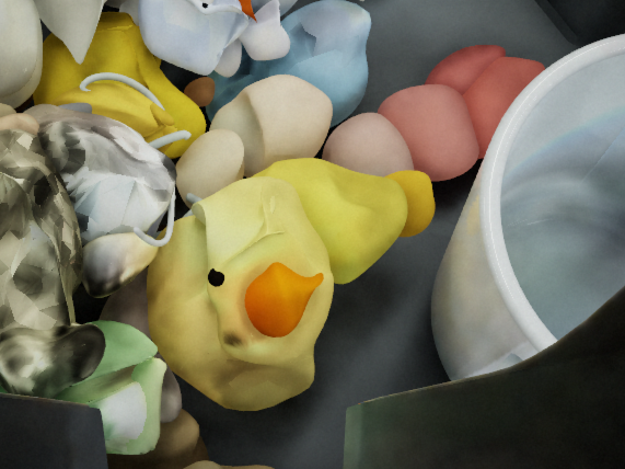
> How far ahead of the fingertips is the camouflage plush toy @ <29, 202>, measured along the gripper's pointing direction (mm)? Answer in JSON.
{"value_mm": 76}
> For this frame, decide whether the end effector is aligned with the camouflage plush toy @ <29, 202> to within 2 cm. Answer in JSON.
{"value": false}
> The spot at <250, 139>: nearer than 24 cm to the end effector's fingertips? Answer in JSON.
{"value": true}
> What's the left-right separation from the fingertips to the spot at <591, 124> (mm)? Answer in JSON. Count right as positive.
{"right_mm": 79}
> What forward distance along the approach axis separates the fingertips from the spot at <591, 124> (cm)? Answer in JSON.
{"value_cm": 11.4}
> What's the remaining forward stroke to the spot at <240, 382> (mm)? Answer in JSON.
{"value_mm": 83}
